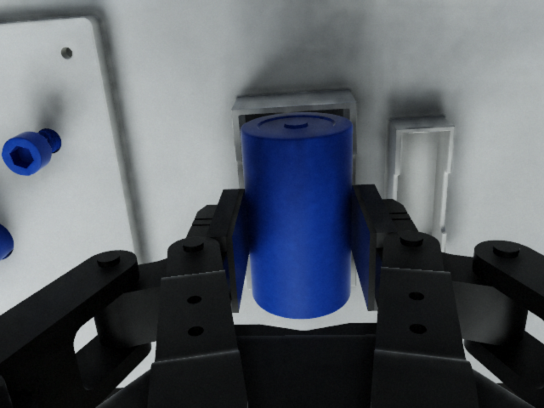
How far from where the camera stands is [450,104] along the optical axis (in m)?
0.172

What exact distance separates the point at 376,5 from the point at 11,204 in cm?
14.7

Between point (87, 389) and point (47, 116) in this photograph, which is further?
point (47, 116)

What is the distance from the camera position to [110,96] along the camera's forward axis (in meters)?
0.170

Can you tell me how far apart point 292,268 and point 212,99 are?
0.220 ft

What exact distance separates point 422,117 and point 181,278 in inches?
4.53

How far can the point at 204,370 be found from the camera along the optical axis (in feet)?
0.213

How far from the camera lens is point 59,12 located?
0.165 metres

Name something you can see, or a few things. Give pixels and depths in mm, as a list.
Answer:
- thick blue cylinder (299, 248): 145 mm
- small blue bolt (24, 153): 160 mm

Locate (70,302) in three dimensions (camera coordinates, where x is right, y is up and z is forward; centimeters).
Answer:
(-3.9, -1.9, 9.5)

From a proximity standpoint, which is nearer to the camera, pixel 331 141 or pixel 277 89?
pixel 331 141

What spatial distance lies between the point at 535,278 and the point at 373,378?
0.167 ft

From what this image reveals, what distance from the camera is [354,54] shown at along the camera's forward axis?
16.7 centimetres

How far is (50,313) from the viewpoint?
0.092m

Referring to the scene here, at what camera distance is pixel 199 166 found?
184 mm

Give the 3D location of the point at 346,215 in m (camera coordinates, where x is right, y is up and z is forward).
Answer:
(0.022, -0.003, 0.149)

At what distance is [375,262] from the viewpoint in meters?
0.123
